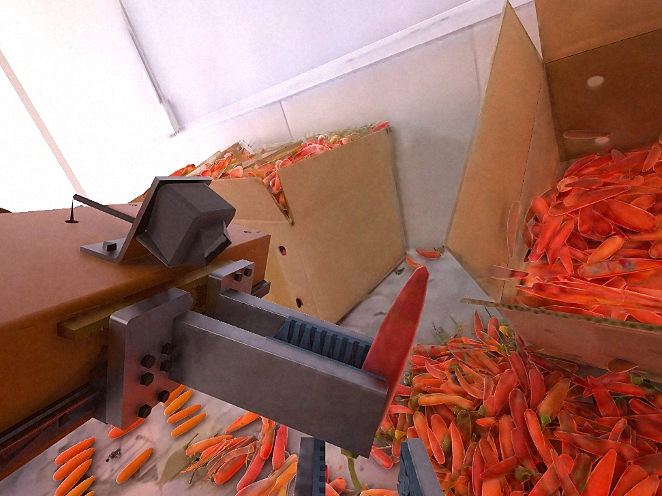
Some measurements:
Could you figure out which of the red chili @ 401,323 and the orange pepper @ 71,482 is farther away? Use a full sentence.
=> Of the red chili @ 401,323 and the orange pepper @ 71,482, the one with the larger depth is the orange pepper.
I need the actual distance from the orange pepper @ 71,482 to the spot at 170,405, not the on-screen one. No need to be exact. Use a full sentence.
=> The segment joining the orange pepper @ 71,482 and the spot at 170,405 has a length of 0.13 meters.
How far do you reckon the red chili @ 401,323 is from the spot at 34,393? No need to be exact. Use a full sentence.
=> The estimated distance from the spot at 34,393 to the red chili @ 401,323 is 0.10 meters.
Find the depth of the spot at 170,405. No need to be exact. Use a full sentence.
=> The distance from the camera to the spot at 170,405 is 0.48 meters.
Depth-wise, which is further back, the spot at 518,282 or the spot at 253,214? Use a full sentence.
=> Of the spot at 518,282 and the spot at 253,214, the camera is farther from the spot at 253,214.
